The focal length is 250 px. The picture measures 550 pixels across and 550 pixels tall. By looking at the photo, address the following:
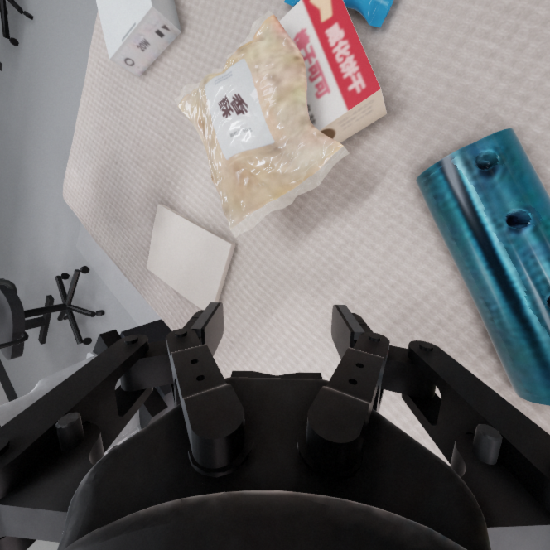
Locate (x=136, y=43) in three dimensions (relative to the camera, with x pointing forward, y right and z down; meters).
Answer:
(0.289, -0.170, -0.284)

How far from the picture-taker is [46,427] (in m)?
0.063

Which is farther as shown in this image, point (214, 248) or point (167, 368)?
point (214, 248)

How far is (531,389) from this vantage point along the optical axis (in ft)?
0.539

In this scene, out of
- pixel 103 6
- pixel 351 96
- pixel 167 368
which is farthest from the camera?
pixel 103 6

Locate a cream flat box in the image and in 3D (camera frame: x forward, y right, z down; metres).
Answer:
[173, 248], at (0.331, -0.137, -0.036)

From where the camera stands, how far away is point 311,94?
18.5 centimetres

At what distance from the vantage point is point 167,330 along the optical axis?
19.66 inches

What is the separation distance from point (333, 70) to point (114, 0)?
31.7 cm

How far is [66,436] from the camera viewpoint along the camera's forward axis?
64 millimetres

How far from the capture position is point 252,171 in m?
0.180

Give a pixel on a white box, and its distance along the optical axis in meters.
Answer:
(125, 21), 0.278 meters

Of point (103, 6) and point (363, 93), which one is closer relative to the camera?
point (363, 93)

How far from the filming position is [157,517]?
2.6cm

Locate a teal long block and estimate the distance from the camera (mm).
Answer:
(520, 296), 155 mm

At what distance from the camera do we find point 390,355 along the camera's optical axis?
10.4cm

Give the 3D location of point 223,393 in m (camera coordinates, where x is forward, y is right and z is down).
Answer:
(0.064, -0.013, 0.030)

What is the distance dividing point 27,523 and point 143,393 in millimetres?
48

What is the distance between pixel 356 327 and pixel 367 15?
242 mm

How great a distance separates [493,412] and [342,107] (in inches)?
7.57
